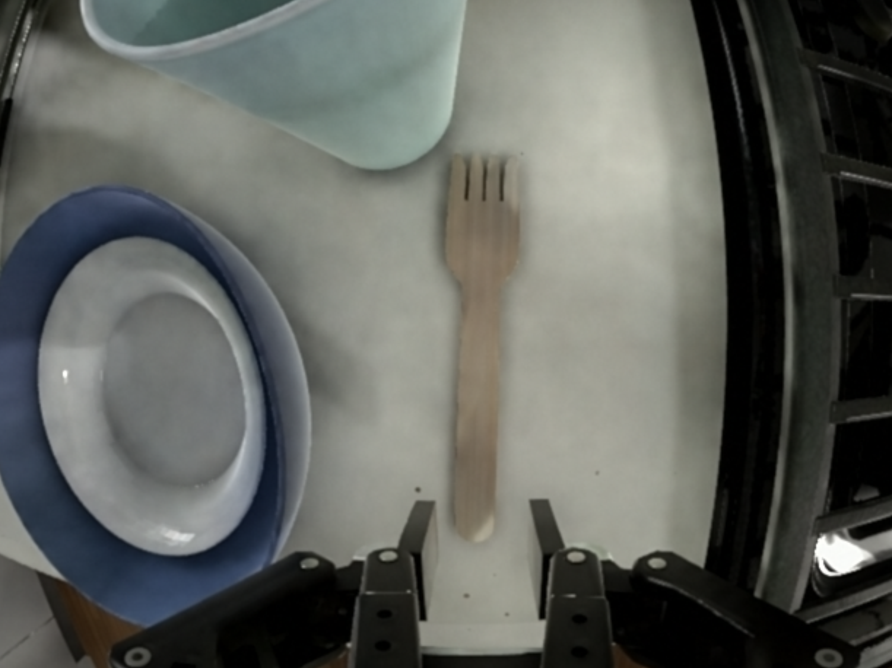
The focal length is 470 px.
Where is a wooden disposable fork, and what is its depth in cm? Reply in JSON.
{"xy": [472, 234], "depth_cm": 17.7}
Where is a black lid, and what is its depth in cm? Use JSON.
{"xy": [864, 10], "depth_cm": 11.4}
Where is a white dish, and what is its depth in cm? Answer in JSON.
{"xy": [123, 385], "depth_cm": 18.1}
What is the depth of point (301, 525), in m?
0.20
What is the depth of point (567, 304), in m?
0.18
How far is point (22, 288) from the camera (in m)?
0.13
